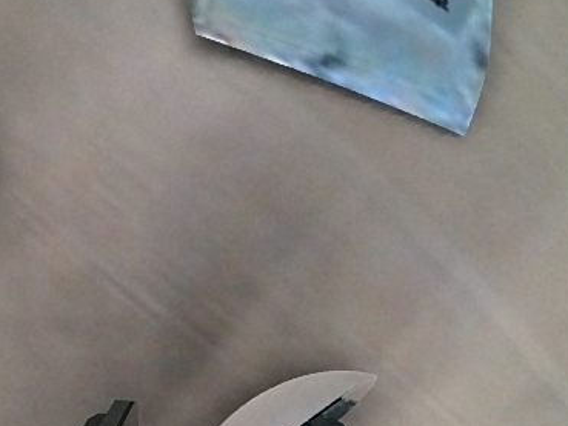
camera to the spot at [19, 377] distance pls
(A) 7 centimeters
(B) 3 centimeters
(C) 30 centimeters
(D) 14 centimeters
(D)
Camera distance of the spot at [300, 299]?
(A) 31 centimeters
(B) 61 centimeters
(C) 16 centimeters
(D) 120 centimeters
(C)
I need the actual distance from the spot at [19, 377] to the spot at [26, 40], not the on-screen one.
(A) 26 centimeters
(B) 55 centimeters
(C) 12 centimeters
(C)
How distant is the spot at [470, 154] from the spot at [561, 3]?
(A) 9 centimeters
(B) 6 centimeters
(A)
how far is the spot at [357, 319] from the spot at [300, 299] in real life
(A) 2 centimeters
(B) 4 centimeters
(A)
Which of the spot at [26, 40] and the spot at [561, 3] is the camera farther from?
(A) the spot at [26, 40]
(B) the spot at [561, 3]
(B)
